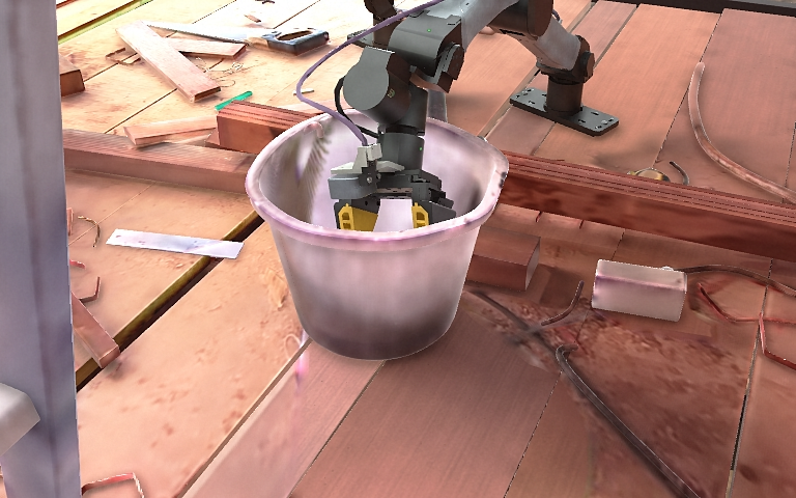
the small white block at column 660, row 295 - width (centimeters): 6.1
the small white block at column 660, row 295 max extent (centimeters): 10.7
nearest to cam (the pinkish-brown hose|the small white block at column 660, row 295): small white block
